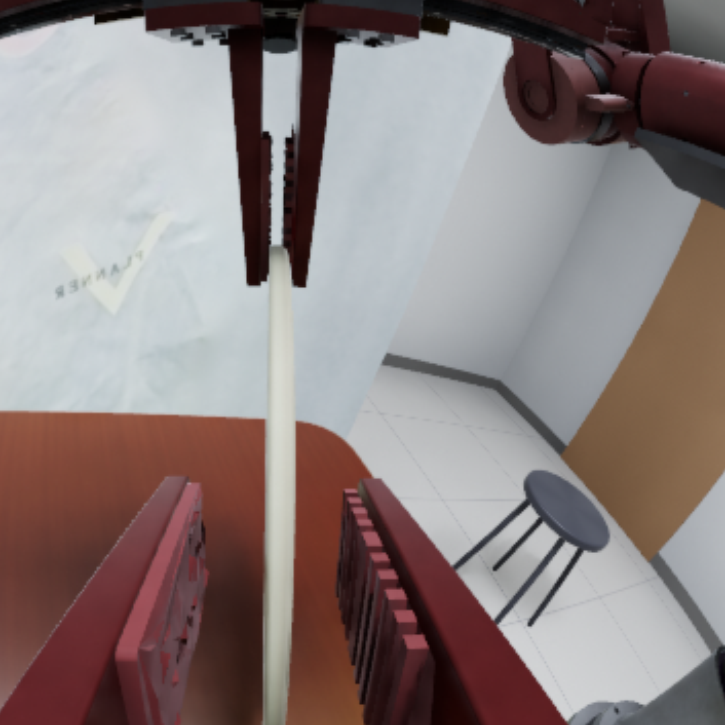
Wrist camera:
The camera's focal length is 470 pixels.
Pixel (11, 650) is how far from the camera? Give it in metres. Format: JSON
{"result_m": 0.149}
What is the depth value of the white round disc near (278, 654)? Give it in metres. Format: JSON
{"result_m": 0.075}
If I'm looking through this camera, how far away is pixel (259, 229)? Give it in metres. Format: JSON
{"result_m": 0.127}
